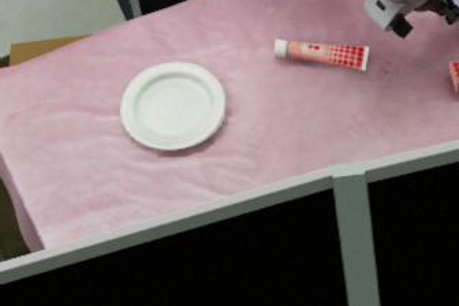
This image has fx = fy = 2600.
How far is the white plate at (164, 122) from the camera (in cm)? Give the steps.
Actual span ≈ 18.4 cm
Edges: (120, 106), (226, 106)
Apparent span = 226 - 120 = 106 px
Distance = focal length × actual span / apparent span = 2600 × 18.4 / 106 = 451.3 cm
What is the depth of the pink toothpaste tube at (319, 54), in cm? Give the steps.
Actual span ≈ 14.3 cm
Edges: (285, 52), (367, 58)
Apparent span = √((367 - 285)² + (58 - 52)²) = 82 px
Distance = focal length × actual span / apparent span = 2600 × 14.3 / 82 = 453.4 cm
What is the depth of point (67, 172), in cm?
444.1
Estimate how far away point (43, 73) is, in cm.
455.4
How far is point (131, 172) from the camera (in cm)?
443.7
